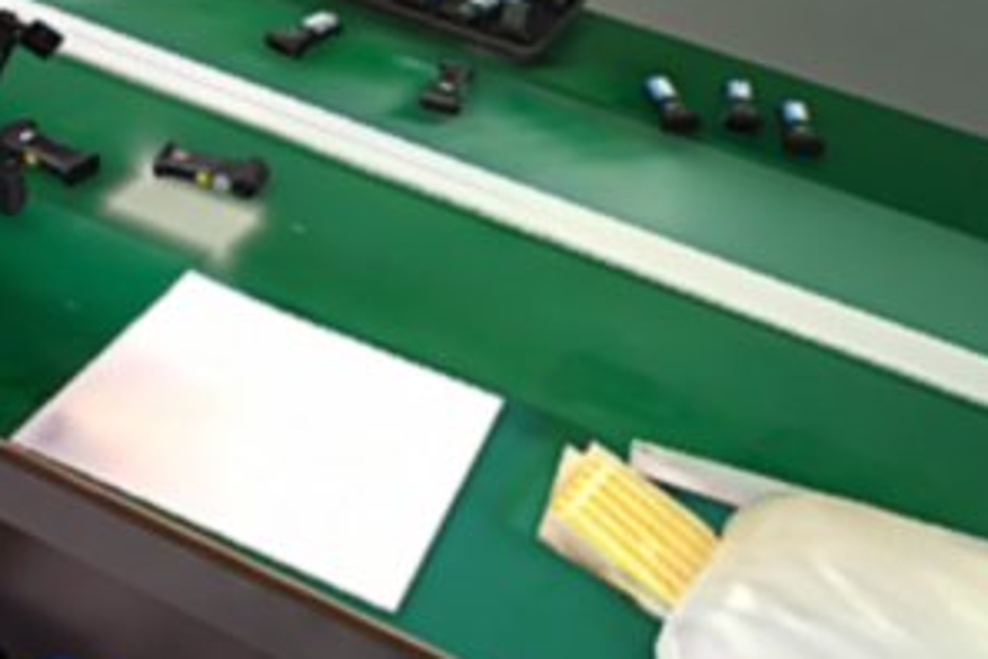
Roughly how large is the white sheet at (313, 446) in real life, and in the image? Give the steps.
True size ≈ 43.9 cm
Edges: (103, 352), (449, 507)
Size in pixels = √((449 − 103)² + (507 − 352)²) = 379 px
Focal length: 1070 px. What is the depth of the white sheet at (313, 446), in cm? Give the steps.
Distance from the camera = focal length × true size / size in pixels = 1070 × 43.9 / 379 = 123.9 cm
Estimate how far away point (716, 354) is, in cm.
144.6
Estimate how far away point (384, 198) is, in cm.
161.4
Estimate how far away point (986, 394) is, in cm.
145.3
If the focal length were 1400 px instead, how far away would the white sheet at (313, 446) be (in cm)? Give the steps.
Distance from the camera = focal length × true size / size in pixels = 1400 × 43.9 / 379 = 162.2 cm
